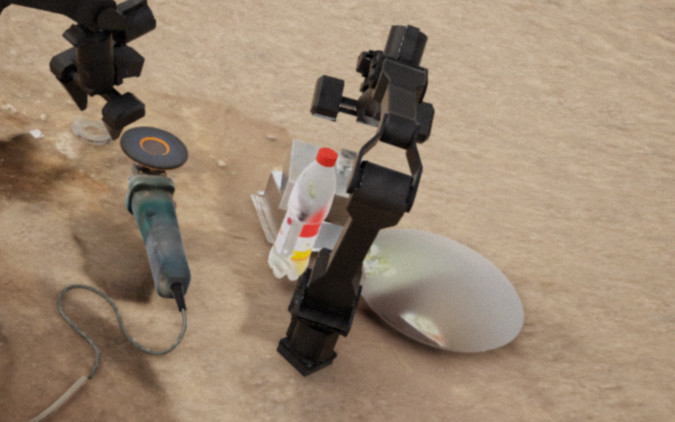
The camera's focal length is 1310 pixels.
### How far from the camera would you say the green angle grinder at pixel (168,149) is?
2.06 m

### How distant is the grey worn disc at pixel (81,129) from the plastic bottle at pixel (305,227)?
0.47 m

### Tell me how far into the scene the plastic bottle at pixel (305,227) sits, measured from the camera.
1.98 m

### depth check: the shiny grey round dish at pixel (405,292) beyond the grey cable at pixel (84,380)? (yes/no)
Yes

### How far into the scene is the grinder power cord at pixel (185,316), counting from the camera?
1.85 m

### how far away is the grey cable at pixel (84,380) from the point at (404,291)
0.56 m

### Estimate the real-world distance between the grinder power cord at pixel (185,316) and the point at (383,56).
0.47 m

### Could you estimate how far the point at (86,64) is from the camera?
2.07 m

